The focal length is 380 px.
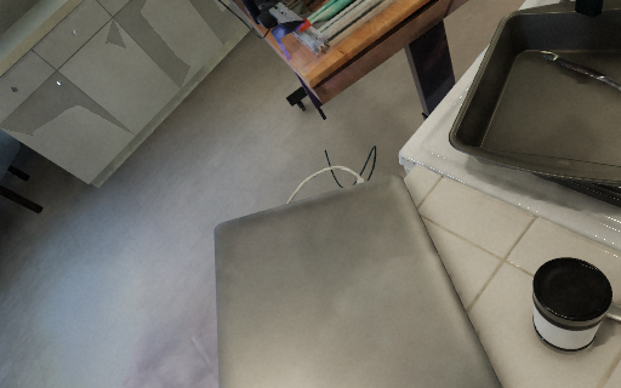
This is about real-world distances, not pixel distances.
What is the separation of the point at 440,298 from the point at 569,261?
0.132 m

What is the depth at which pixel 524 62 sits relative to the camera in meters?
0.473

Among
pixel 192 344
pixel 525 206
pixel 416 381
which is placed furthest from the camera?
pixel 192 344

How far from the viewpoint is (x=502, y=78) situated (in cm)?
46.5

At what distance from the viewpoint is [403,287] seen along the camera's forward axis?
38.4 centimetres

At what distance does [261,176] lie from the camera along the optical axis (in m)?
2.014

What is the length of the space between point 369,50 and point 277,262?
24.11 inches

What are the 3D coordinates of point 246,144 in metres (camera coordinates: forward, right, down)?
(2.216, -0.371, -0.286)

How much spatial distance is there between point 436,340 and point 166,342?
1641 millimetres

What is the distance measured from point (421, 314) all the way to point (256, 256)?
191mm

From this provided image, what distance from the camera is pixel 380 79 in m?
2.006

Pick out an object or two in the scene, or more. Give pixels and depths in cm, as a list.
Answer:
- seasoning jar [548, 336]: 30.1 cm
- metal spoon [551, 55]: 45.7 cm

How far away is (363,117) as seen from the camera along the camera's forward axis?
75.30 inches

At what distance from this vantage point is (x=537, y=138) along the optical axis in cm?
41.1

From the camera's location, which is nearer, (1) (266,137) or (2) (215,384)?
(2) (215,384)

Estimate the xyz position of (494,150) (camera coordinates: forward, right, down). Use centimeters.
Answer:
(37.2, 18.0, -4.2)

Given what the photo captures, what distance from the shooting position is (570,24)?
43.6cm
